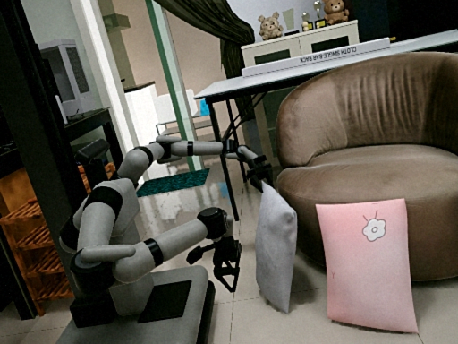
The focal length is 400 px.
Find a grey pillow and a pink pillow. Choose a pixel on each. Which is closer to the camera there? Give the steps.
Grey pillow: at (274, 269), depth ≈ 141.1 cm
Pink pillow: at (369, 292), depth ≈ 123.3 cm
Depths: 123.3 < 141.1
Answer: pink pillow
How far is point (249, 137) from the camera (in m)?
3.35
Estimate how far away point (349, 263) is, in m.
1.26
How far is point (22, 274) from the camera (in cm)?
173.2
